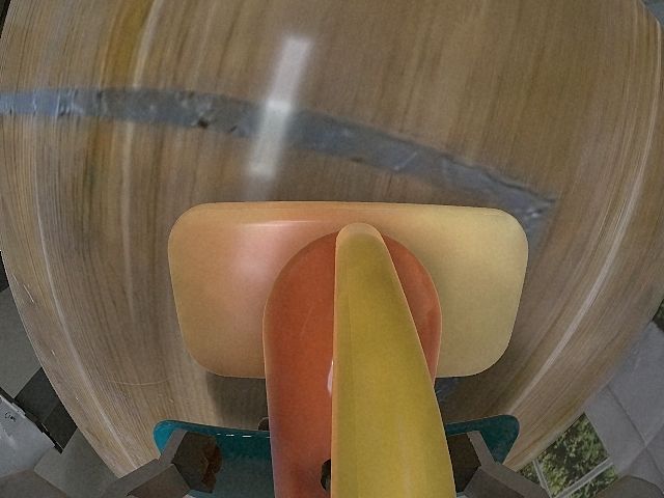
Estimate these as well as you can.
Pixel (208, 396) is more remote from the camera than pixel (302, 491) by 5.6 in.
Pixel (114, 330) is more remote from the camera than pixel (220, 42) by 3.0 in.
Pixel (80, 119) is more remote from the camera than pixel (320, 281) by 2.4 in.
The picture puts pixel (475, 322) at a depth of 3.1 in.
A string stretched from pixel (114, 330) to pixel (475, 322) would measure 10.1 in.
